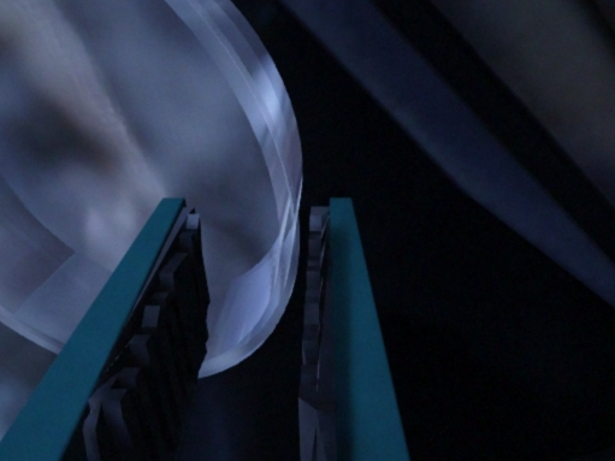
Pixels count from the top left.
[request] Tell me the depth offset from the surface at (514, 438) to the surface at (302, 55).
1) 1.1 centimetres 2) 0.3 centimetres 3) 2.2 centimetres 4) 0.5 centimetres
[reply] 3
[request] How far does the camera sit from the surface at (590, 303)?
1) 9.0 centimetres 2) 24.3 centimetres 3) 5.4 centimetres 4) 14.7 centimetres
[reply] 1
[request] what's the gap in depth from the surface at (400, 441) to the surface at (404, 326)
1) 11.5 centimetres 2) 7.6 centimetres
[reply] 2
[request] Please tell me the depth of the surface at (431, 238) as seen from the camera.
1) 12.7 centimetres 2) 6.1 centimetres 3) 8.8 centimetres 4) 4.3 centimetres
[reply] 1
